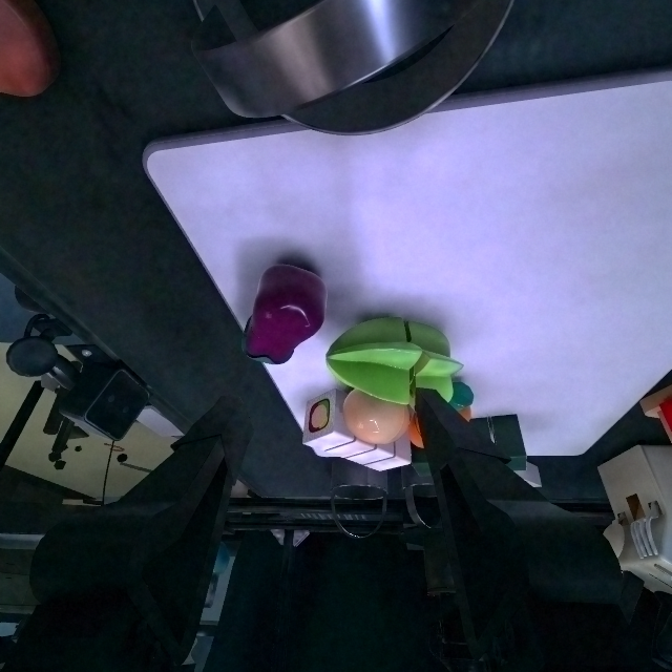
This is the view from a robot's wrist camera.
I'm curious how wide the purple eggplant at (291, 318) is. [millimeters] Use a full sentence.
The estimated width of the purple eggplant at (291, 318) is 34 mm.

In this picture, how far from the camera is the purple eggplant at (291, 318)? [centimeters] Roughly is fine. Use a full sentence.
The distance from the camera to the purple eggplant at (291, 318) is 18 cm.

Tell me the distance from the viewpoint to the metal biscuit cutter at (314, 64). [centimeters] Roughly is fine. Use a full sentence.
In this image, the depth of the metal biscuit cutter at (314, 64) is roughly 6 cm.

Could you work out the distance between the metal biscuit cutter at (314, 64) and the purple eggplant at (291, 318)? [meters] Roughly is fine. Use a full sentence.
Going straight from the metal biscuit cutter at (314, 64) to the purple eggplant at (291, 318) covers 0.13 m.

